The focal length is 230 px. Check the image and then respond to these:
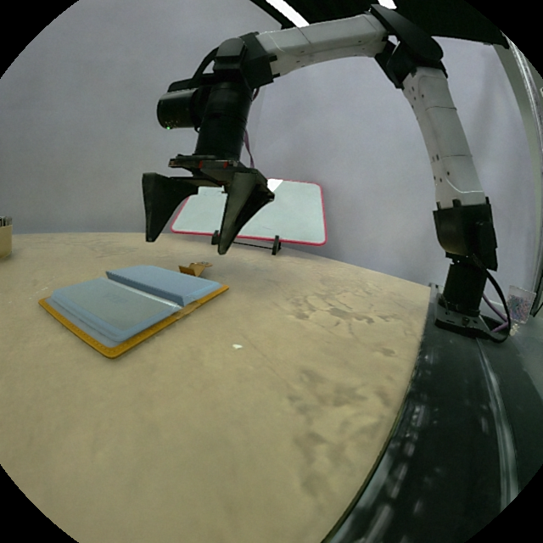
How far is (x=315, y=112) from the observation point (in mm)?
697

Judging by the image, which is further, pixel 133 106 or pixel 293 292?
pixel 133 106

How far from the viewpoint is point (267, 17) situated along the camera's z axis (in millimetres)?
647

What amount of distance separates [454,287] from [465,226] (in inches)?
3.23

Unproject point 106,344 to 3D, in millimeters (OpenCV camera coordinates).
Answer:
(-87, 39, 95)

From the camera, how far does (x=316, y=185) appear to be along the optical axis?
2.375 ft

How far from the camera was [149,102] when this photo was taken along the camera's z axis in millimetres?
514

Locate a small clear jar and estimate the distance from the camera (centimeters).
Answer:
[521, 307], 21.8 centimeters

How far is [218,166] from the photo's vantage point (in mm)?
201

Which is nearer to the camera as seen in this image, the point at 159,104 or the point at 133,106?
the point at 159,104

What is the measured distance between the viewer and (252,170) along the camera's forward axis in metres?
0.19

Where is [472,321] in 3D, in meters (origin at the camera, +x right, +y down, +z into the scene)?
(0.239, 0.059, 0.195)

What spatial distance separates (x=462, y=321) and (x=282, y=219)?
498mm

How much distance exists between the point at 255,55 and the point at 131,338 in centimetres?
31.4

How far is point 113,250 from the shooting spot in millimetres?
322

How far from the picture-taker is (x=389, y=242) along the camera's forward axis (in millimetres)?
584

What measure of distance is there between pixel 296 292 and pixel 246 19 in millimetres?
1236

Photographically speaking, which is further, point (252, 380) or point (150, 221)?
point (150, 221)
